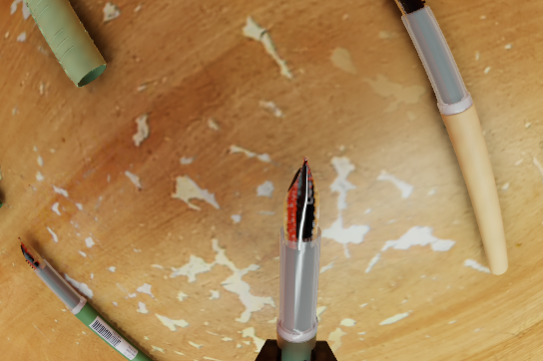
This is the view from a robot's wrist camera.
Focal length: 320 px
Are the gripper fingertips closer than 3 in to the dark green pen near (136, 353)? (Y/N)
N

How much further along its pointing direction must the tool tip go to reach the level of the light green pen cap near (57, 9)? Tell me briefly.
Still 1.0 in.

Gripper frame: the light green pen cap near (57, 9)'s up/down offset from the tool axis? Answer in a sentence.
Moving 4.4 in up aligns it.

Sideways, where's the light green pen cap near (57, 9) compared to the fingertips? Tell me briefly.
For the light green pen cap near (57, 9): 3.1 in left.

